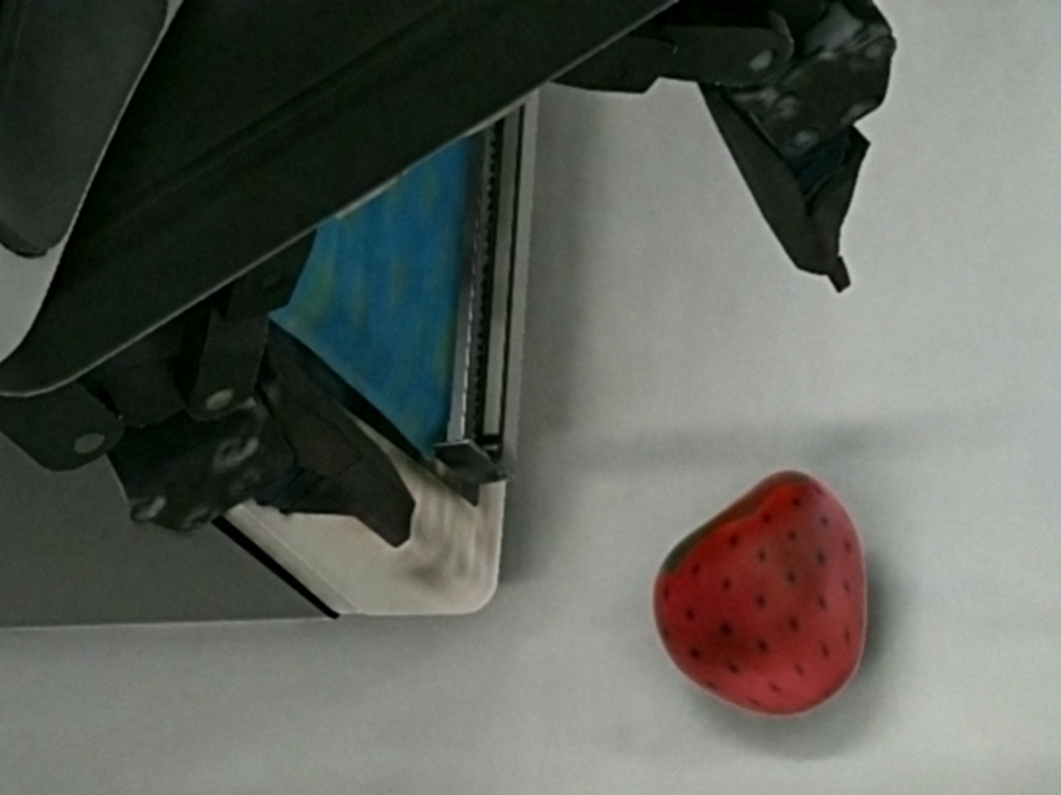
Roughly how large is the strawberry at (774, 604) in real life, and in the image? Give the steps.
Actual span ~ 4.6 cm
Opposite edges: (683, 673), (860, 540)
Span in the image = sqrt((860 - 683)**2 + (673 - 540)**2) = 221 px
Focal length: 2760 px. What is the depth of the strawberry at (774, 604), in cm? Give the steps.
Depth = focal length * actual span / span in the image = 2760 * 4.6 / 221 = 57.4 cm
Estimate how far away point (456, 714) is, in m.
0.61
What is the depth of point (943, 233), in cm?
61.3
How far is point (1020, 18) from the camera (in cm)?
62.6
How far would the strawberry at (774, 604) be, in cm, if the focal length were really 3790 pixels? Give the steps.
Depth = focal length * actual span / span in the image = 3790 * 4.6 / 221 = 78.9 cm
